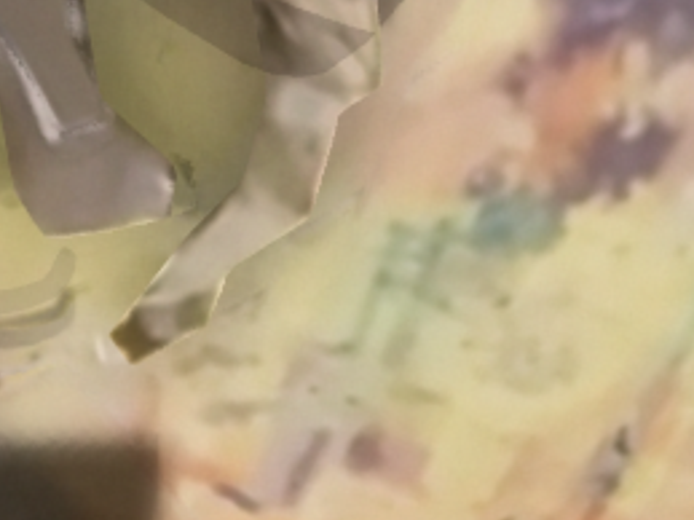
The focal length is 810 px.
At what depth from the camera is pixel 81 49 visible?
0.091 metres

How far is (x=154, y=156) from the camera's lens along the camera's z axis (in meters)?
0.101

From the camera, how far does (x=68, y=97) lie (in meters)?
0.096

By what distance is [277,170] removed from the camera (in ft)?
0.312

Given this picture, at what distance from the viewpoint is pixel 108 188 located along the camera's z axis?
0.102m

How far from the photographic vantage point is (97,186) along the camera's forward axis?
0.335ft

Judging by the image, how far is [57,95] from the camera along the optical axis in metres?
0.096

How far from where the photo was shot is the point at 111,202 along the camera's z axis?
0.103 metres
